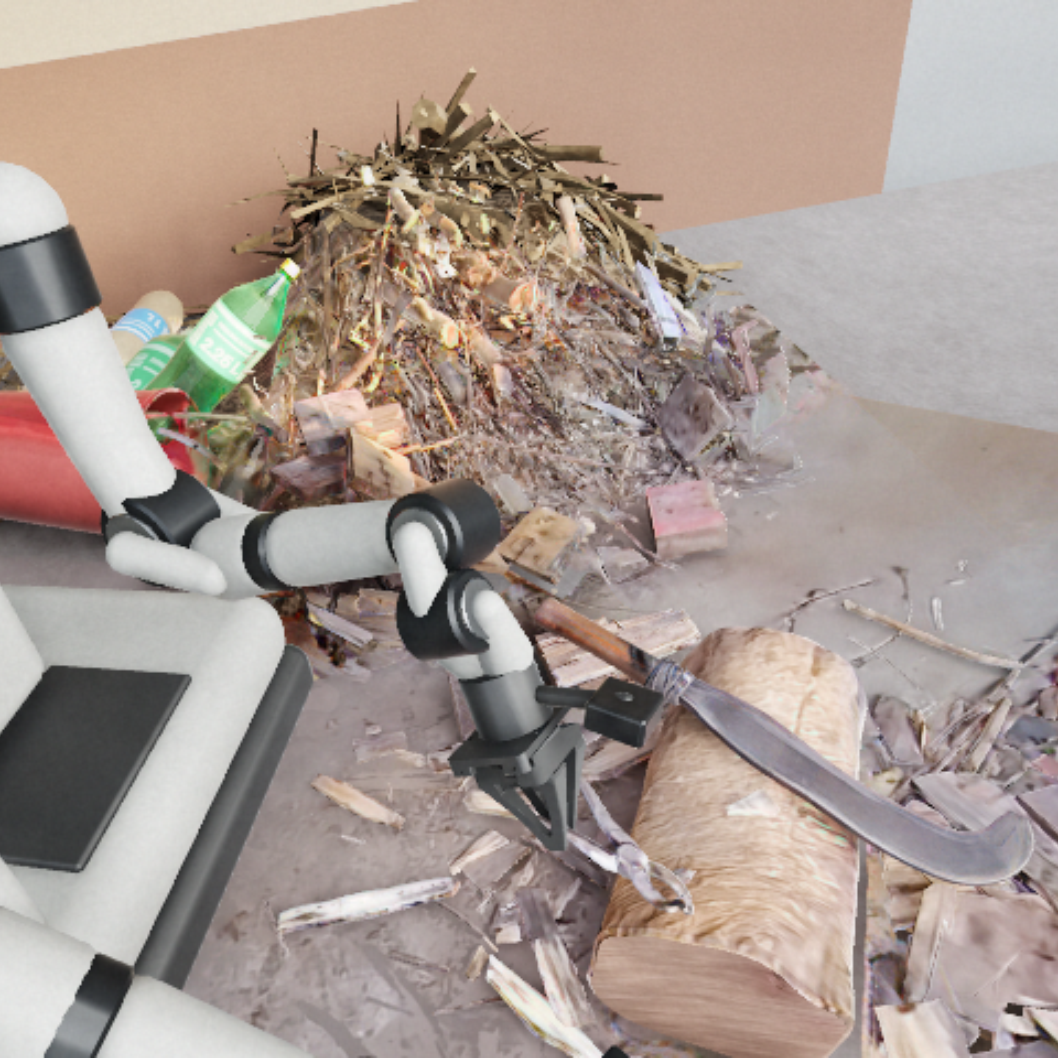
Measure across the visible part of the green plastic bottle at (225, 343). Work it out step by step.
True span ~ 10.2 cm
Opposite edges: (200, 322), (253, 367)
Span in the image = sqrt((253 - 200)**2 + (367 - 322)**2) = 70 px
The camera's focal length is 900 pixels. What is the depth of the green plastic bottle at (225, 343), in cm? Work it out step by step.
Distance from the camera = focal length * true span / span in the image = 900 * 10.2 / 70 = 131.1 cm
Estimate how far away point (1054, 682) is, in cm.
94.3
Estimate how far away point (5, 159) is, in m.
1.825
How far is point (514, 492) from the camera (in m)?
1.237
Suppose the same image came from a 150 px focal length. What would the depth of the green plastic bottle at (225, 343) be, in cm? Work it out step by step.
Distance from the camera = focal length * true span / span in the image = 150 * 10.2 / 70 = 21.9 cm
